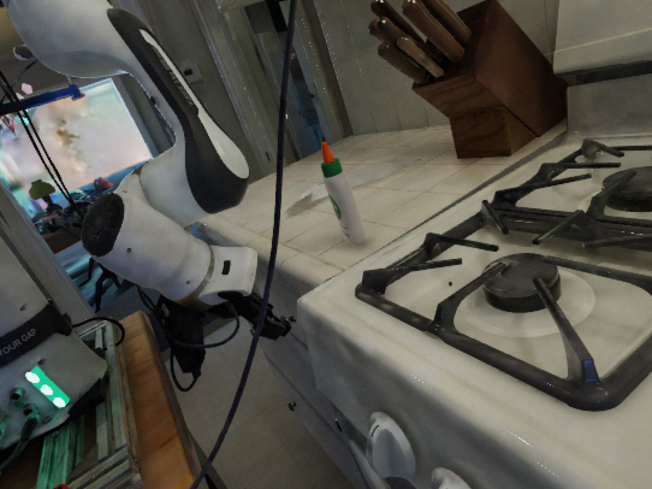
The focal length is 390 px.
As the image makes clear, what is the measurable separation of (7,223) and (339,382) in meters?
1.92

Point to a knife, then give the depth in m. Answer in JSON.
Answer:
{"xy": [442, 37], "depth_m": 0.562}

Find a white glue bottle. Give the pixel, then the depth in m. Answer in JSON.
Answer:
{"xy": [341, 205], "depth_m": 0.526}

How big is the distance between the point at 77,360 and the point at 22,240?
152.0cm

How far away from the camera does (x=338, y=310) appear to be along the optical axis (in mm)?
424

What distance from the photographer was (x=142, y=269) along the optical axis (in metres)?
0.43

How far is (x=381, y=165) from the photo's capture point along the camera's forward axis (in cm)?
84.1

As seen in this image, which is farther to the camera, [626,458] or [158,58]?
[158,58]

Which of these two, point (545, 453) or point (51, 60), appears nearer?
point (545, 453)

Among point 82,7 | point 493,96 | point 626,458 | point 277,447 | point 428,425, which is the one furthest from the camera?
point 277,447

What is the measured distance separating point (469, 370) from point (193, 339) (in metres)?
0.35

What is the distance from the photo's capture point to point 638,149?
0.56m

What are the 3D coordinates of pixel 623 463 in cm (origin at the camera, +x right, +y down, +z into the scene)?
(15.5, 11.5, 20.9)

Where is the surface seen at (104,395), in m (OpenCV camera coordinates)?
(-0.335, 0.228, 0.566)

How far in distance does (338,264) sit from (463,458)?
0.959ft

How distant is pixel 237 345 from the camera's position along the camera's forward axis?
2147 millimetres

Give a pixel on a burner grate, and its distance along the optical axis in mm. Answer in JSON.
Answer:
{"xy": [624, 381], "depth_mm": 243}

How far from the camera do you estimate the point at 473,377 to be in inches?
11.37

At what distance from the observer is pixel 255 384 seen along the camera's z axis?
179.3 cm

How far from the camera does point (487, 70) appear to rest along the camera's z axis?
0.60 meters
